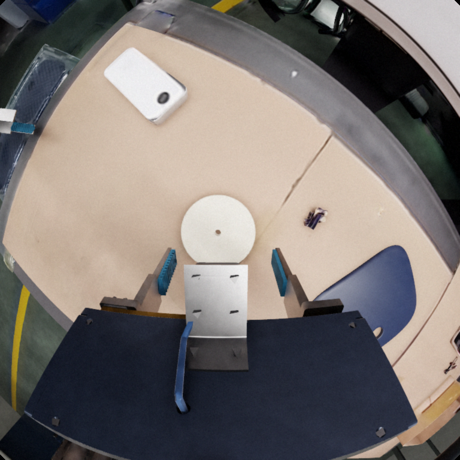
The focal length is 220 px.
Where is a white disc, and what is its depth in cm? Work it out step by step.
Pixel: (232, 223)
Edge pixels: (181, 228), (255, 229)
Apparent size = sqrt((255 - 181)^2 + (229 - 228)^2) = 74 px
Physical size: about 10.2 cm
Distance = focal length * physical size / apparent size = 220 * 10.2 / 74 = 30.3 cm
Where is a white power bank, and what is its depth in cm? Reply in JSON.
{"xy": [150, 78], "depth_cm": 26.3}
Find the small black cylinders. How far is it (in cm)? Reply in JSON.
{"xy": [311, 220], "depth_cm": 30.4}
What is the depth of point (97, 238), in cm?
31.7
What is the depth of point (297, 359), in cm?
8.2
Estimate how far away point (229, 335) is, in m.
0.092
